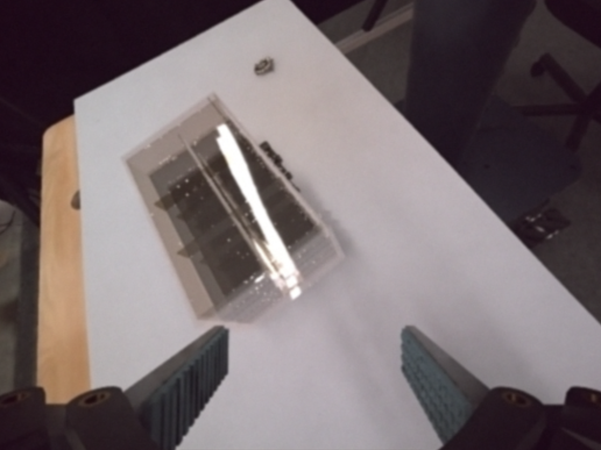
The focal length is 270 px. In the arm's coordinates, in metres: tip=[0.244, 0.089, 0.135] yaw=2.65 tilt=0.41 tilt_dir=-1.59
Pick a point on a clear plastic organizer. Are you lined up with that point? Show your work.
Clear plastic organizer: pixel (220, 236)
Where the gripper would land: (346, 337)
Offset right in the image ≈ -0.095 m
Offset up in the image ≈ 0.081 m
Image right, in the arm's axes = (cos(yaw), sin(yaw)) = (cos(2.65), sin(2.65)) = (-0.882, 0.472)
Image up, in the arm's axes = (-sin(yaw), cos(yaw)) = (-0.472, -0.882)
Move = offset right · image right + offset up · image up = -0.095 · (-0.882, 0.472) + 0.081 · (-0.472, -0.882) = (0.046, -0.116) m
Target = tip + move = (0.244, 0.089) + (0.046, -0.116) = (0.290, -0.027) m
Distance to move = √(0.046² + (-0.116)²) = 0.125 m
Lined up (within 0.02 m)? 0.125 ≥ 0.02, so no
